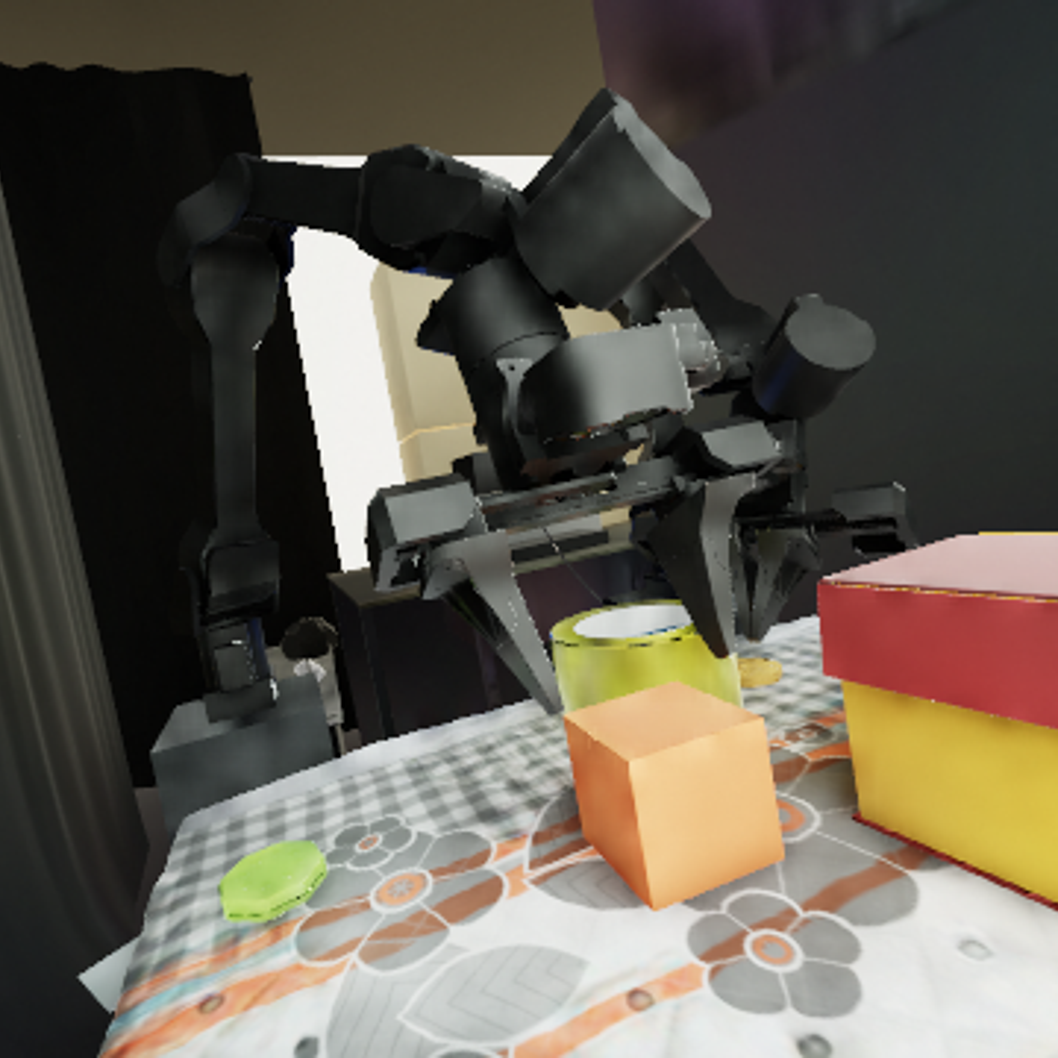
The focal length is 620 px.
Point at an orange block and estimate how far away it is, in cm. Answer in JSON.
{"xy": [659, 818], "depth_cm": 22.2}
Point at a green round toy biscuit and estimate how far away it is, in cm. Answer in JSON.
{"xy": [271, 871], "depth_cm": 27.4}
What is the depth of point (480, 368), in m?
0.284
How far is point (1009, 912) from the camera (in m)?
0.196
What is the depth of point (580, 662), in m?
0.362
